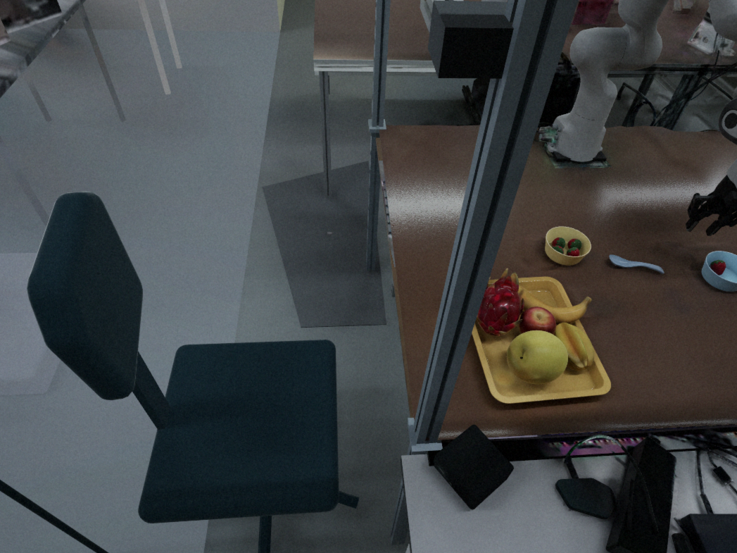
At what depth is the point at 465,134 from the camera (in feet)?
5.61

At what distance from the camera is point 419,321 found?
3.714ft

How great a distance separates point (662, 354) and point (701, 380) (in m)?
0.09

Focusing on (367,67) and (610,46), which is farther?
(367,67)

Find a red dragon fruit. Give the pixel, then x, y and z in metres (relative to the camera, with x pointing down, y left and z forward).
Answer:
(502, 300), at (0.053, -0.297, 1.053)

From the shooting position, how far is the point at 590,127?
1516 mm

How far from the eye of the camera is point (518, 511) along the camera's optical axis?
0.86 metres

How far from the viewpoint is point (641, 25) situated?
1.27m

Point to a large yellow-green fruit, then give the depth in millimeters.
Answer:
(538,355), 940 millimeters

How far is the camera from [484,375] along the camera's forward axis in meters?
1.03

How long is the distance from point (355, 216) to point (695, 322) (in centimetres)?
168.0

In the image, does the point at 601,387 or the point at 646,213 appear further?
the point at 646,213

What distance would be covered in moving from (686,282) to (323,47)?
1733mm

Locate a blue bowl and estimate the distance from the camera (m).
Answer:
(733,280), 1.250 m

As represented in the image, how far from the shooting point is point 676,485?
2.939 feet

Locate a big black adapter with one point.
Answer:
[647, 542]

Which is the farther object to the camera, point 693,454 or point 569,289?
point 569,289

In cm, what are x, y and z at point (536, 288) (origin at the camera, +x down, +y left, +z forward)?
(3.0, -42.5, 119.9)

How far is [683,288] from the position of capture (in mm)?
1230

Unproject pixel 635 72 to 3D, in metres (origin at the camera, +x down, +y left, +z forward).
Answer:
(-0.944, -1.238, 2.219)

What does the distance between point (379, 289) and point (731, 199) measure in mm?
1391
